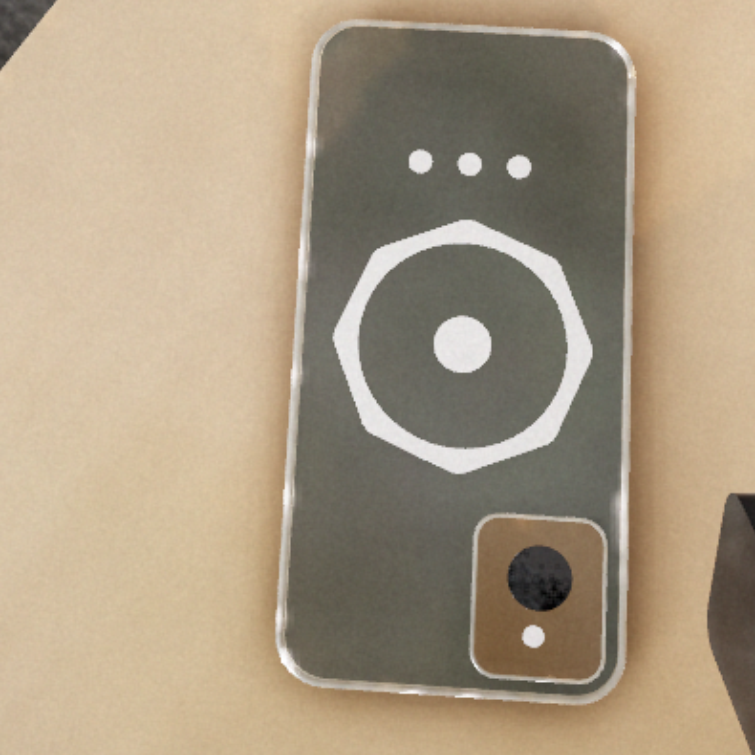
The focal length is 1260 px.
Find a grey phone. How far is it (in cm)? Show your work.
Location: (457, 146)
Edge pixels: (447, 695), (485, 27)
Size in pixels = √((485 - 447)² + (695 - 27)²) = 669 px
Physical size ≈ 14.7 cm
Distance = focal length · physical size / size in pixels = 1260 · 14.7 / 669 = 27.7 cm
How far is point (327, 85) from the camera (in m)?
0.286
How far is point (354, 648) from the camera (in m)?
0.264
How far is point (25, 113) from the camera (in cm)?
29.7
